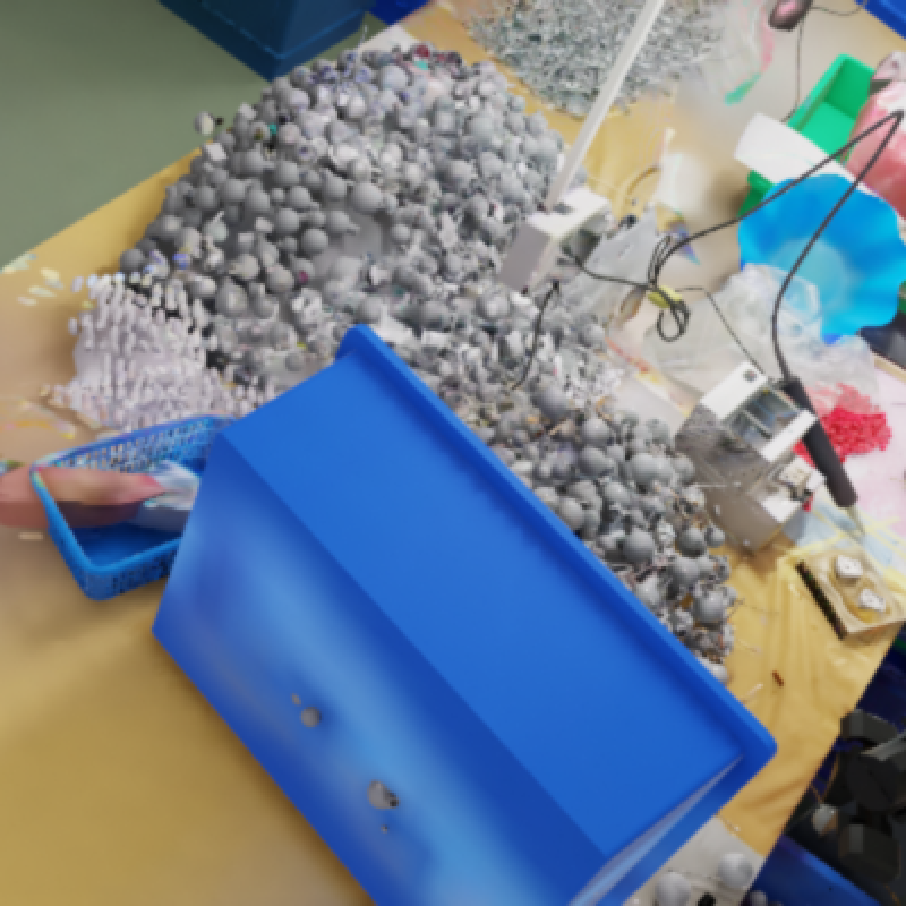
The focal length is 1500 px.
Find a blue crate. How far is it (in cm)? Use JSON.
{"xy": [447, 657], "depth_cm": 127.1}
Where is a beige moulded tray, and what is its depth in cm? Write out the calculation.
Location: (845, 610)
Edge pixels: (825, 550), (875, 631)
Apparent span = √((875 - 825)² + (631 - 550)²) = 95 px
Physical span ≈ 12.2 cm
Depth = focal length × physical span / apparent span = 1500 × 12.2 / 95 = 192.6 cm
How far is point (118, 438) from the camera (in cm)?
169.7
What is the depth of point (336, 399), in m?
1.41
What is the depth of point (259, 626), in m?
1.45
